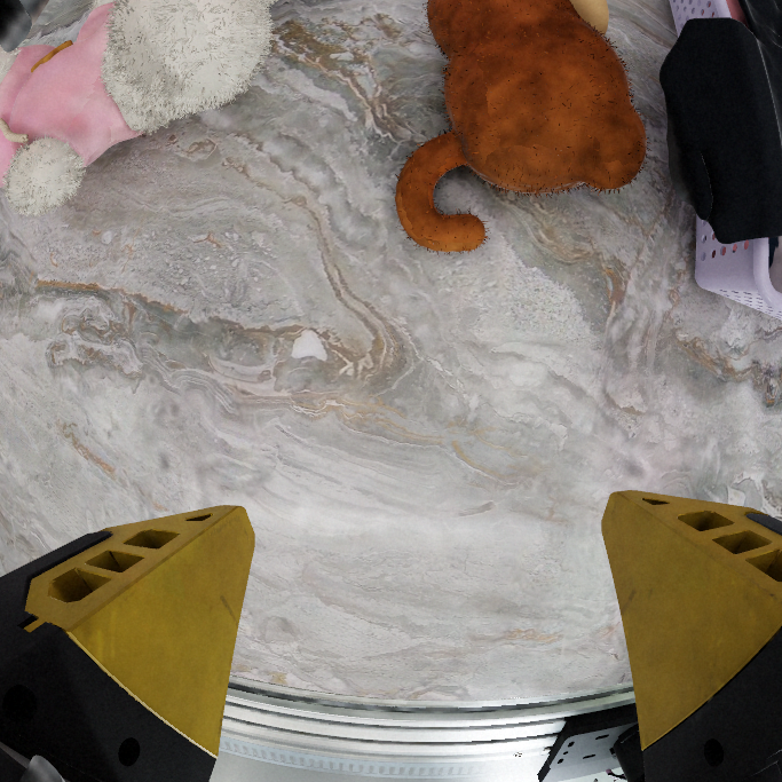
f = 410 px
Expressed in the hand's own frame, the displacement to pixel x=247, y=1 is 6.8 centimetres left, 16.4 centimetres up and 7.8 centimetres forward.
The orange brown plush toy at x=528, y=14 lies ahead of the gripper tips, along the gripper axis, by 13.2 centimetres.
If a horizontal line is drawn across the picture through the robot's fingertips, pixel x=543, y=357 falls above it.
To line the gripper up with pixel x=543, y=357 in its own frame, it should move 7.5 centimetres right and 1.4 centimetres down.
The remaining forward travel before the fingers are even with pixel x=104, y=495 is 11.3 centimetres.
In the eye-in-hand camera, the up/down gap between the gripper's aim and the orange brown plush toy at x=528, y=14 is 18.3 centimetres up.
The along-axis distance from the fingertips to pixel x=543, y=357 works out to 15.6 centimetres.
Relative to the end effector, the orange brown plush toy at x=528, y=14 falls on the right.
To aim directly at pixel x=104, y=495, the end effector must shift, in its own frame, down.
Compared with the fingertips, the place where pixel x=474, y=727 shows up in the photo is lower.
